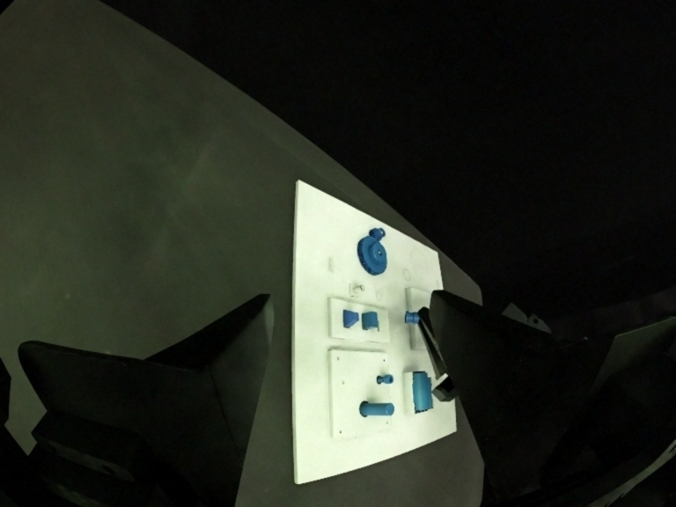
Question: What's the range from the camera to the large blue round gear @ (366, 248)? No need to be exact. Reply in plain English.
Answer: From where the picture was taken, the large blue round gear @ (366, 248) is about 48 cm away.

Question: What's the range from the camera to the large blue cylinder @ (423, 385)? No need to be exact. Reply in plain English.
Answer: From where the picture was taken, the large blue cylinder @ (423, 385) is about 44 cm away.

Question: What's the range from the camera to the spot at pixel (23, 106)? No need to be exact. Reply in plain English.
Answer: From where the picture was taken, the spot at pixel (23, 106) is about 18 cm away.

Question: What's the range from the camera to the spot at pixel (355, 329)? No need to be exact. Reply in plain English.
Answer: From where the picture was taken, the spot at pixel (355, 329) is about 40 cm away.

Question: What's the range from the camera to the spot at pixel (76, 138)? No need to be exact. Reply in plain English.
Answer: From where the picture was taken, the spot at pixel (76, 138) is about 22 cm away.

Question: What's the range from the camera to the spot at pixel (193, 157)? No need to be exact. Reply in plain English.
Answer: From where the picture was taken, the spot at pixel (193, 157) is about 32 cm away.

